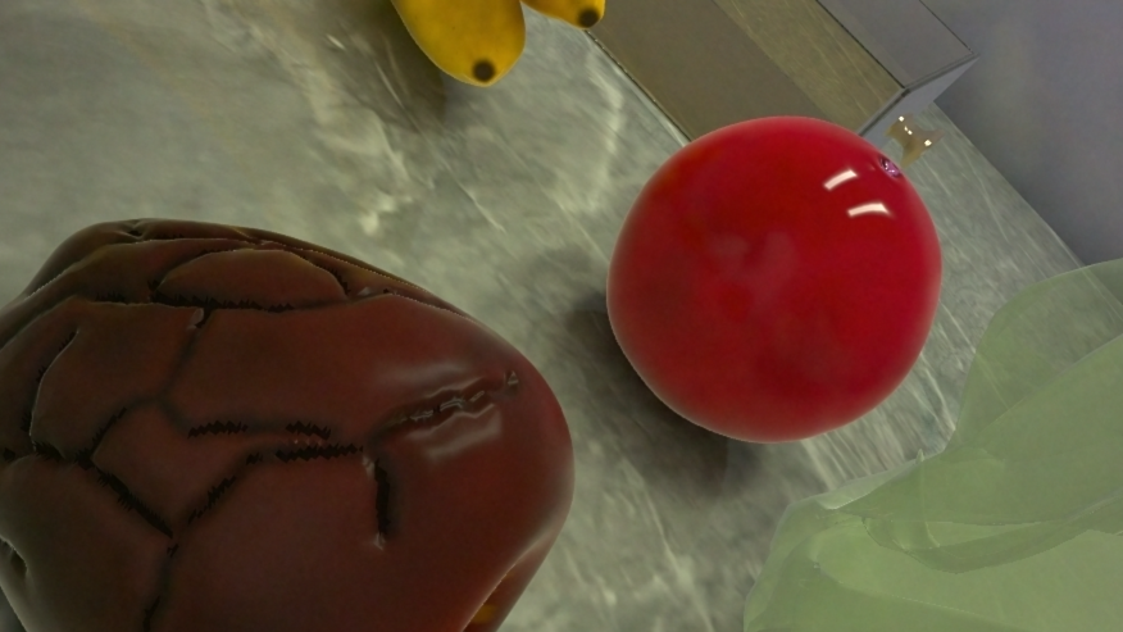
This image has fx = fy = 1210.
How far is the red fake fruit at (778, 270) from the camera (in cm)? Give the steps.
Real span ≈ 7.0 cm
Edges: (701, 426), (849, 130)
Span in the image = √((849 − 701)² + (426 − 130)²) = 331 px
Distance = focal length × real span / span in the image = 1210 × 7.0 / 331 = 25.6 cm
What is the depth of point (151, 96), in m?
0.235
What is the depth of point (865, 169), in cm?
24.7
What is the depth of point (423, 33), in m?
0.303
